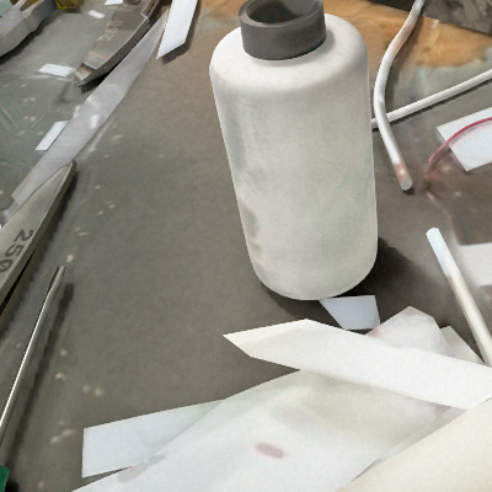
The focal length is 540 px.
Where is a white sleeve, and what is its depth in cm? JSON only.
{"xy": [410, 25], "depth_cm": 37.9}
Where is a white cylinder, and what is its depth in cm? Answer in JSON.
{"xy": [303, 169], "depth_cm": 19.0}
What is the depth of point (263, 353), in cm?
19.4
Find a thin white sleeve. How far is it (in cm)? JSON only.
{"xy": [486, 76], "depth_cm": 34.0}
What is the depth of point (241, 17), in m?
0.174
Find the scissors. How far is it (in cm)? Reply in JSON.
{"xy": [124, 36], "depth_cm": 42.4}
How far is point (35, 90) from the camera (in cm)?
40.8
